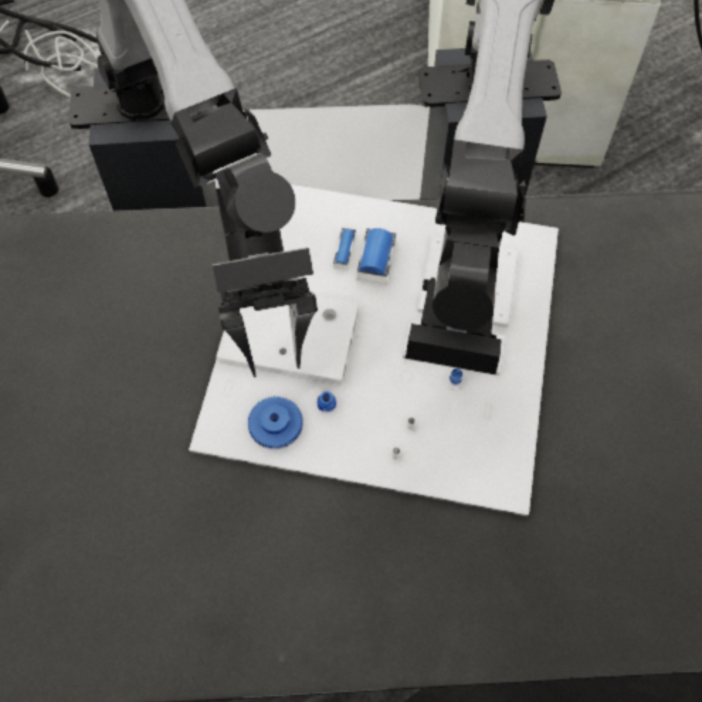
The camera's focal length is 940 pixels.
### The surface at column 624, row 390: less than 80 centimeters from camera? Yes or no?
no

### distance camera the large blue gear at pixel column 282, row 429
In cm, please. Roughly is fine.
107 centimeters

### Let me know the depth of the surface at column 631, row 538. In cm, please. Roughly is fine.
104 centimeters

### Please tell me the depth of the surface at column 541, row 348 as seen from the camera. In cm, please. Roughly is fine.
113 centimeters

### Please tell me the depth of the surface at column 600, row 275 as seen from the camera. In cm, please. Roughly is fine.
119 centimeters

